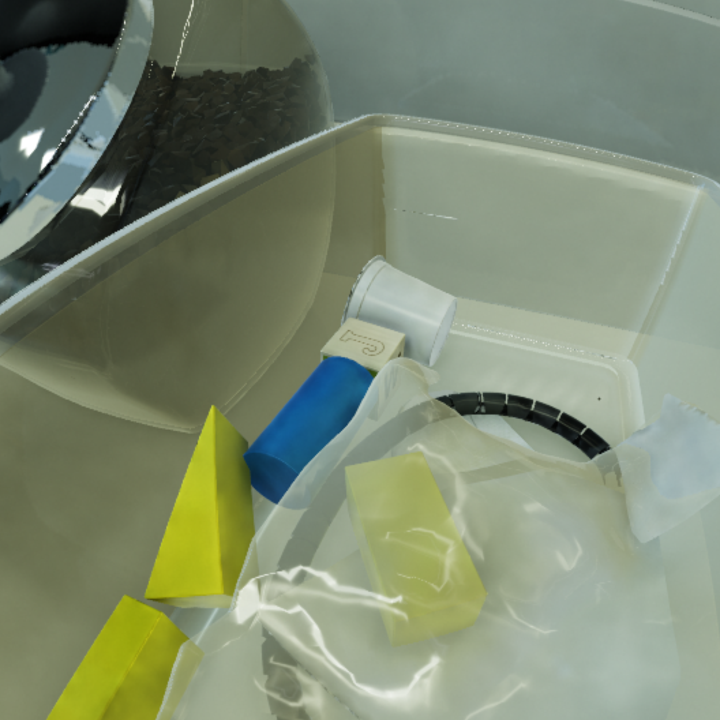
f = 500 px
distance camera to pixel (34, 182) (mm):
111
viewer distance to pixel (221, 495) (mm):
143
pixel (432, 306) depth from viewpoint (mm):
230
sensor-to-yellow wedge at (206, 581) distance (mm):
126
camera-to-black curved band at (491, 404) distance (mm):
219
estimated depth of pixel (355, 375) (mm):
199
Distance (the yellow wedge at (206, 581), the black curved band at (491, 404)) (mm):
144
